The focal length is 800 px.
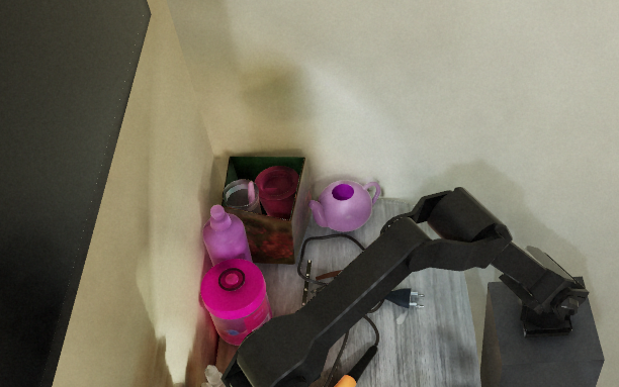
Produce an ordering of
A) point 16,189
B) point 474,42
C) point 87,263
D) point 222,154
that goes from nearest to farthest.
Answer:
point 16,189 < point 87,263 < point 474,42 < point 222,154

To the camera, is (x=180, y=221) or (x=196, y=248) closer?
(x=180, y=221)

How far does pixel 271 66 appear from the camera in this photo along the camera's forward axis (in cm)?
113.6

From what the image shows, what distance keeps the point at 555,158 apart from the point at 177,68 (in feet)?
2.011

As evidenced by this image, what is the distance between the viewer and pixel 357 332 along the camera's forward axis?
1.178 m

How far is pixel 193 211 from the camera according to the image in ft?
3.717

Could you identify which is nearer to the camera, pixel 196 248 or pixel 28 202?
pixel 28 202

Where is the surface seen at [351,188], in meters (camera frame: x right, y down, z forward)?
(0.070, -0.008, 1.328)

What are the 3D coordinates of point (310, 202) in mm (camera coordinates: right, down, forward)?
(1, 14, 1262)

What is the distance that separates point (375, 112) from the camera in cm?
120.2

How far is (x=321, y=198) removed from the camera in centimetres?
128.5

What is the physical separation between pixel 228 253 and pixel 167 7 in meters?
0.356

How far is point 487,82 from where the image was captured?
3.785ft

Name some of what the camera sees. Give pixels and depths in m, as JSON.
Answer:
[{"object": "purple bottle", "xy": [223, 245], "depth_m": 1.149}, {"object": "black power cord", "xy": [394, 295], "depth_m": 1.193}, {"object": "purple toy teapot", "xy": [334, 202], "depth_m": 1.264}]

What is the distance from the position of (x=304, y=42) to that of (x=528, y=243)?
60.5cm

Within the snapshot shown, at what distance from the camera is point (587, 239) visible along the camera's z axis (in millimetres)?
1434

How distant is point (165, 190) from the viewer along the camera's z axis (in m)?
1.001

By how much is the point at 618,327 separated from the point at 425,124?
748 mm
